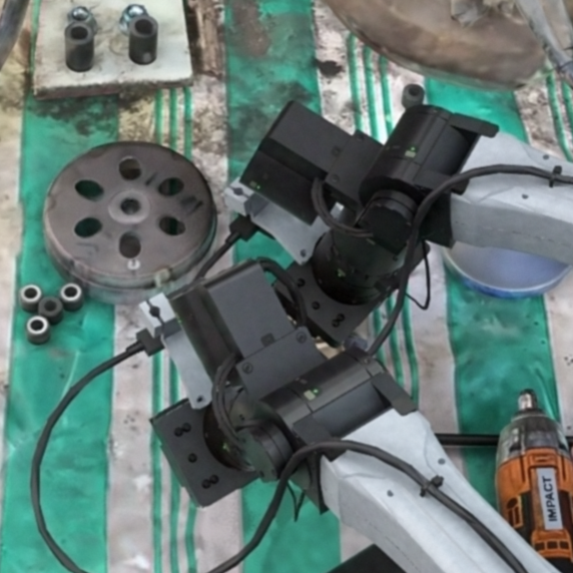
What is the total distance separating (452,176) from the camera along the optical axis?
1082 millimetres

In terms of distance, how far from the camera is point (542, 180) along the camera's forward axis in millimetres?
1073

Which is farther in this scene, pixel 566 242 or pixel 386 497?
pixel 566 242

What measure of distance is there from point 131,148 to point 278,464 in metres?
0.507

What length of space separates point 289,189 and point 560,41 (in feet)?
1.066

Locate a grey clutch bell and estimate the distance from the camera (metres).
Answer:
(125, 214), 1.365 metres

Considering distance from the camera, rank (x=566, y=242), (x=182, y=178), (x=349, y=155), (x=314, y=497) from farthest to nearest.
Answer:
(x=182, y=178) > (x=349, y=155) > (x=566, y=242) > (x=314, y=497)

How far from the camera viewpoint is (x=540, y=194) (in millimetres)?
1069

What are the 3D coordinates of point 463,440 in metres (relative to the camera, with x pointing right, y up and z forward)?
(0.132, -0.115, 1.297)

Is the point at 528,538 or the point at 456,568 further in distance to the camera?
the point at 528,538

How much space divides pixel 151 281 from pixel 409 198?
0.314 m

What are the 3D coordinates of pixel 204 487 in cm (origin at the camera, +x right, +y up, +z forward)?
(-5.3, -12.9, 111.5)

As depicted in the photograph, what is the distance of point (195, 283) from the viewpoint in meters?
1.149

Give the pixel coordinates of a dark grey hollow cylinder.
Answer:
(83, 60)

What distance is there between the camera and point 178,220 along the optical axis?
53.92 inches

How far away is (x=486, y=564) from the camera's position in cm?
87.8

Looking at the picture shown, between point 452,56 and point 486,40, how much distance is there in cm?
3.2

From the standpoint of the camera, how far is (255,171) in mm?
1166

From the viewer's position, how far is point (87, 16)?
1476mm
